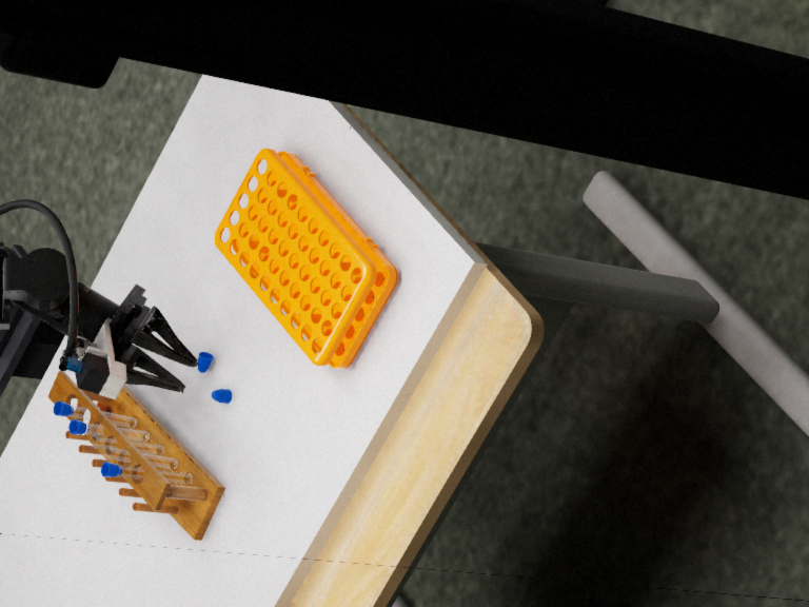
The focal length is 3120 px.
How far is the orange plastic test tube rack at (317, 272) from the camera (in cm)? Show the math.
Real span ≈ 13.6 cm
Opposite edges: (259, 299), (351, 217)
Apparent span = √((351 − 259)² + (299 − 217)²) = 123 px
Distance = focal length × real span / apparent span = 3120 × 13.6 / 123 = 345.0 cm
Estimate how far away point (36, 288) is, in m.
3.259
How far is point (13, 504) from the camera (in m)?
3.648
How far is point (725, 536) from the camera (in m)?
3.620
